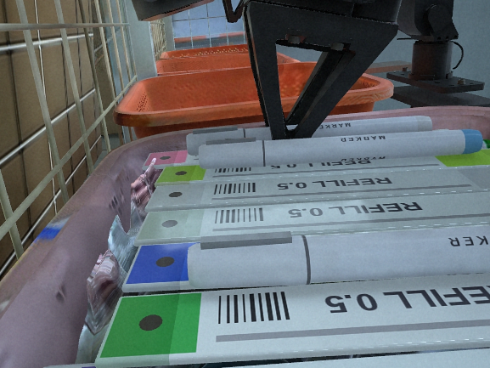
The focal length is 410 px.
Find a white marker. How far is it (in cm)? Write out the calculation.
Pixel: (382, 263)
Endpoints: (411, 230), (414, 276)
Size in pixels = √((414 - 411)² + (276 - 230)²) = 46 px
True size ≈ 1.3 cm
Depth = focal length · true size / size in pixels = 410 · 1.3 / 46 = 11.6 cm
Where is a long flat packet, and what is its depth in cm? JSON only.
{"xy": [170, 331], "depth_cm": 10.8}
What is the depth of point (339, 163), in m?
0.213
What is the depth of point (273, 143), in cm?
21.2
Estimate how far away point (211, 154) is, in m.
0.213
